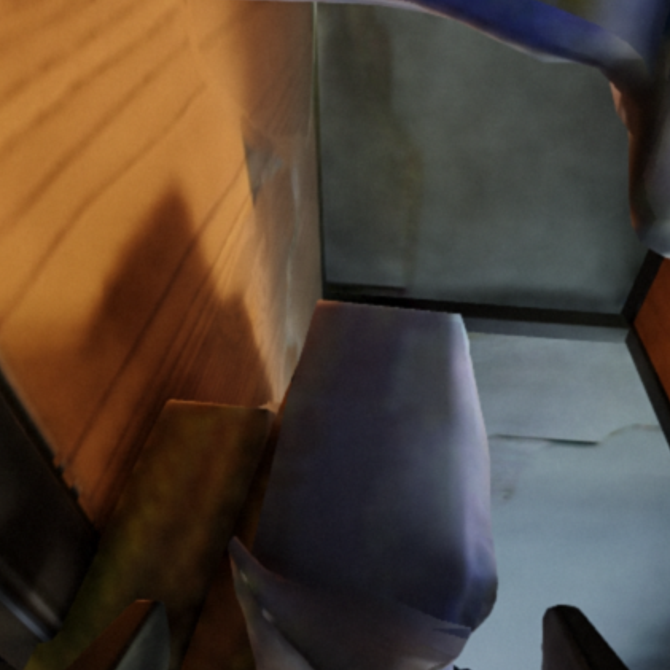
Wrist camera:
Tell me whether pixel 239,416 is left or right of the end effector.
left
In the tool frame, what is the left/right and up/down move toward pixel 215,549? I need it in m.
left by 0.033, down by 0.014
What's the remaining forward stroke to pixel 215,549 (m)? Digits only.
0.027
